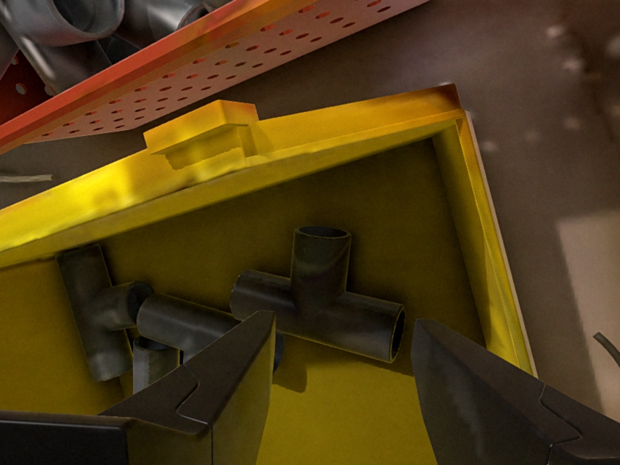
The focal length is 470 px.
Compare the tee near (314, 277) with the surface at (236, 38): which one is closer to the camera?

surface at (236, 38)

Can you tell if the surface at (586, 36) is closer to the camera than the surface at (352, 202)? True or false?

true

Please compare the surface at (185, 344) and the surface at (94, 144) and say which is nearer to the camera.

surface at (185, 344)

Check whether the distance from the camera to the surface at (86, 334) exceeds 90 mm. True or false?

true

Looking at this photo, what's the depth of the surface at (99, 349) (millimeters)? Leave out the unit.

225

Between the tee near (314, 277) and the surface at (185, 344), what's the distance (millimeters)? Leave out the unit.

70

